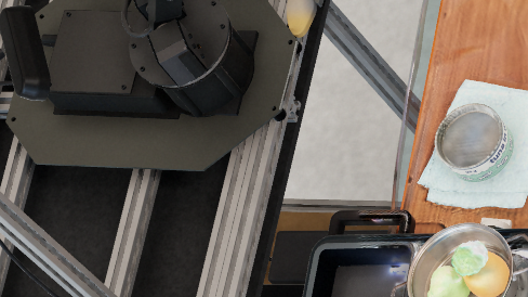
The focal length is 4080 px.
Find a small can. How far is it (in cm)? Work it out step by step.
Position in the image: (479, 144)
Edges: (447, 114), (501, 169)
Size in the image = sqrt((501 - 447)^2 + (169 - 114)^2) = 77 px
Physical size ≈ 7.2 cm
Distance from the camera = focal length * physical size / size in the image = 4080 * 7.2 / 77 = 381.5 cm
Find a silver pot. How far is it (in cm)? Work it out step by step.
Position in the image: (447, 239)
Edges: (410, 265), (515, 290)
Size in the image = sqrt((515 - 410)^2 + (290 - 265)^2) = 108 px
Physical size ≈ 9.9 cm
Distance from the camera = focal length * physical size / size in the image = 4080 * 9.9 / 108 = 374.0 cm
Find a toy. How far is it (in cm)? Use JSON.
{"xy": [482, 271], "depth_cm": 354.0}
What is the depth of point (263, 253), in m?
3.763
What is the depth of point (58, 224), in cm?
387.7
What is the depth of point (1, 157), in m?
3.940
